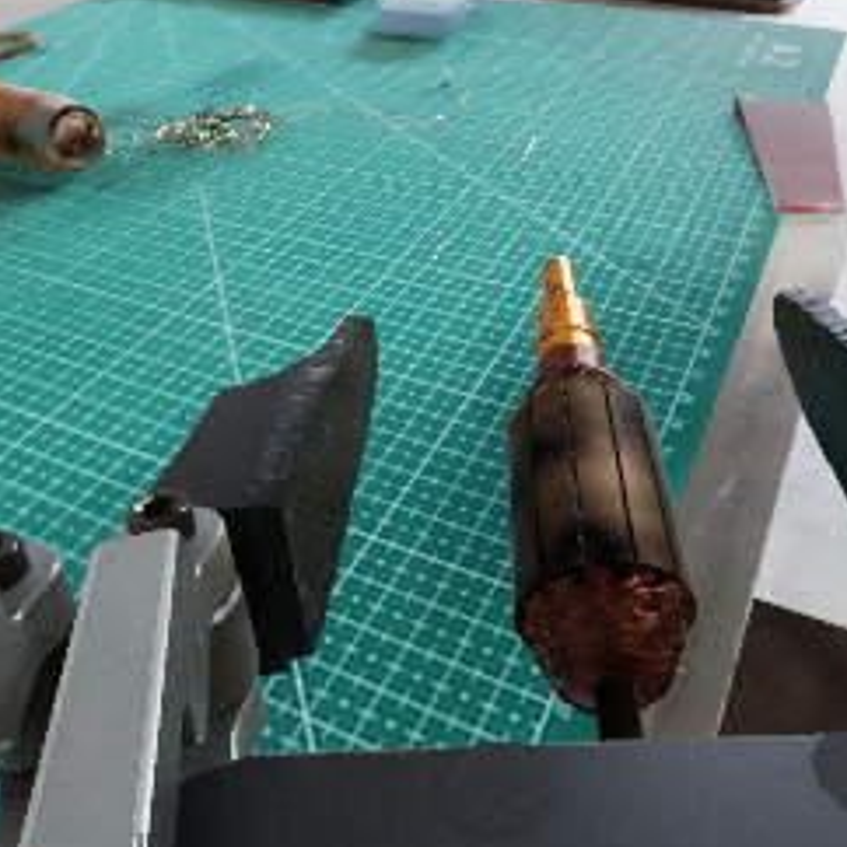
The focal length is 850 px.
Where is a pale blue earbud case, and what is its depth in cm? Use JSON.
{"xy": [442, 12], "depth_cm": 44.1}
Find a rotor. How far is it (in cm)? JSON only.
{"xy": [575, 439], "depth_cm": 16.3}
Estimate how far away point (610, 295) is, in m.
0.254
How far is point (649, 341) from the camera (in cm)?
23.6
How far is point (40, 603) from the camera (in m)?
0.068
